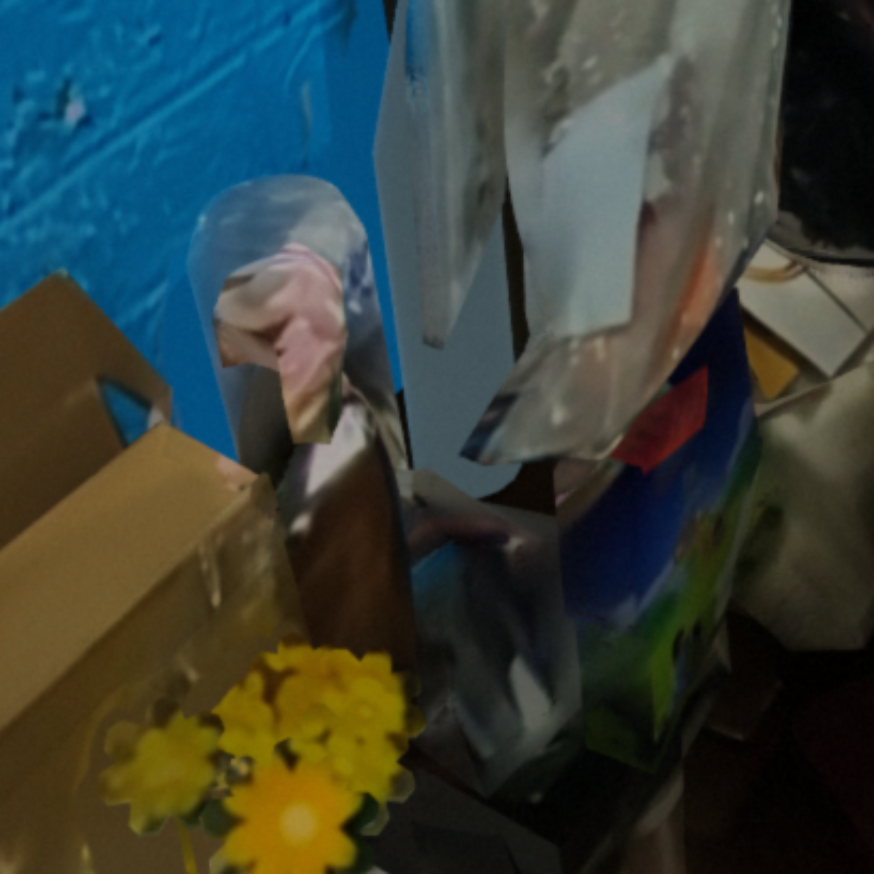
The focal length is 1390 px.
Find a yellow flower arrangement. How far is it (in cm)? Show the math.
Position in the image: (340, 746)
Edges: (130, 829), (412, 792)
Apparent size = sqrt((412 - 130)^2 + (829 - 792)^2) = 284 px
Actual size ≈ 11.3 cm
Depth = focal length * actual size / apparent size = 1390 * 11.3 / 284 = 55.3 cm
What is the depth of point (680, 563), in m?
0.683
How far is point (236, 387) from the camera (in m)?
0.657
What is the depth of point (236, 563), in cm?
56.8
